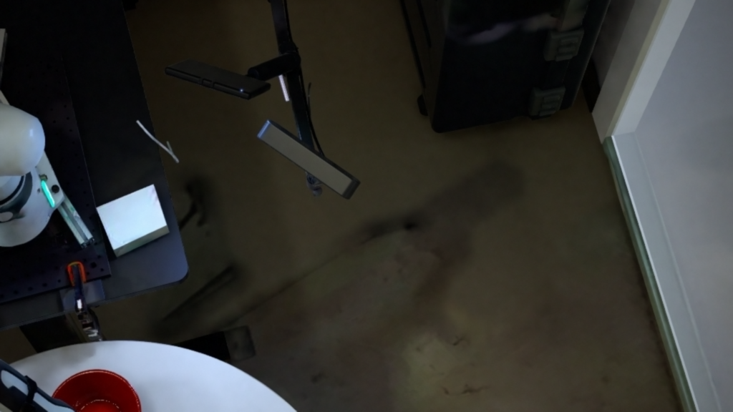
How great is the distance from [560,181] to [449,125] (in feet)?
1.044

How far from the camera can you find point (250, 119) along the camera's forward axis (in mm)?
3594

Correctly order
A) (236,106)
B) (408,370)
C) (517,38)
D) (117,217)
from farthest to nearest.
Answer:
(236,106) → (408,370) → (517,38) → (117,217)

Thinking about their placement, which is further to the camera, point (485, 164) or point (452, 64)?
point (485, 164)

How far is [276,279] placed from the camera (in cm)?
344.0

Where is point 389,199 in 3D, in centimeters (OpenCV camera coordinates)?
(5.5, -1.5, 352.2)

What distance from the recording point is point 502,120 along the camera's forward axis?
351.2cm

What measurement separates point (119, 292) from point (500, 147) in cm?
133.4

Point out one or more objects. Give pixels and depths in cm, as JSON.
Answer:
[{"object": "white box", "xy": [136, 220], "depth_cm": 253.7}]

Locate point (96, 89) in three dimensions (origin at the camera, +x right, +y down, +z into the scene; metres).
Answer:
(-0.502, -0.217, 2.676)

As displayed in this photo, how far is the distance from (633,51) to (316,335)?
38.54 inches

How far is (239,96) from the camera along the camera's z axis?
2156 millimetres

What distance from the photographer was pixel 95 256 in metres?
2.539

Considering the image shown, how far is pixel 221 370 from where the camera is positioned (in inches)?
102.27

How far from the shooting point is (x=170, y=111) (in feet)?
11.801

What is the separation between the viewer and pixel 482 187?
354.0cm

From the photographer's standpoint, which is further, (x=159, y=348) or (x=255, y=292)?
(x=255, y=292)

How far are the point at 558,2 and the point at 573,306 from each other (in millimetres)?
794
